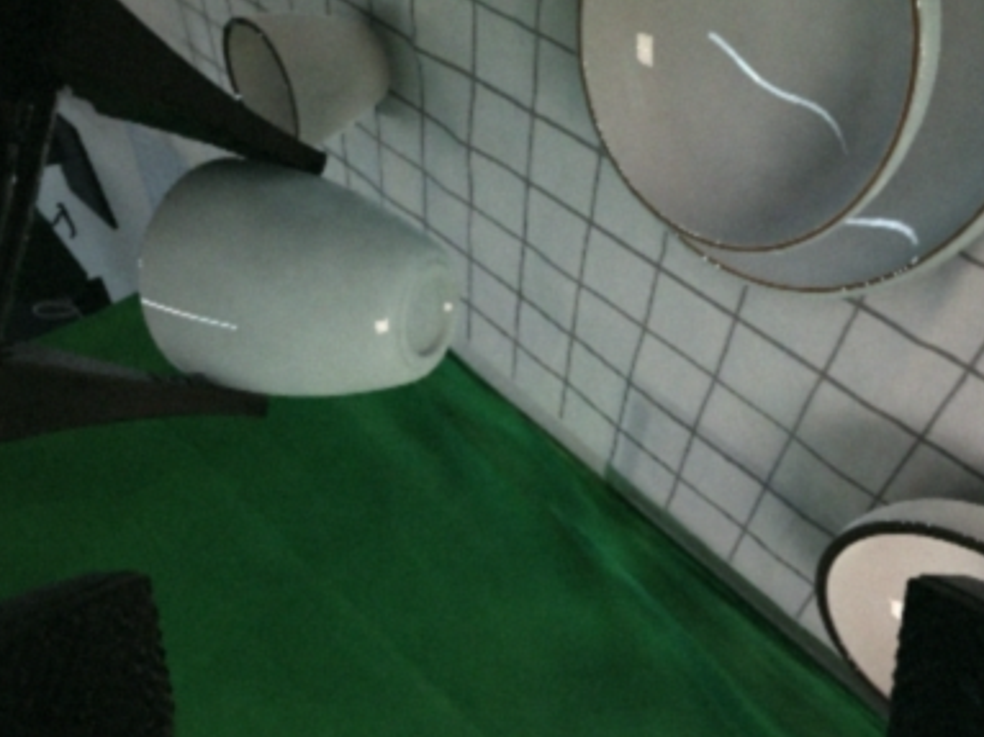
What's the left-right, up-down, front-back correction to get the jaws on the plain pale cup at (340, 304)? Report lengths in inches. Roughly is fine. Answer: The move is 2 inches to the left, 1 inch up and 6 inches forward.
how far left-right is the cup at (340, 68) relative to the hand
Report lengths in inches. Roughly is fine. Answer: It comes to 4 inches to the left.
Estimate how much forward motion is left before the fingertips come level with the cup at (340, 68). Report lengths in inches. Roughly is fine. Answer: Around 15 inches to go.
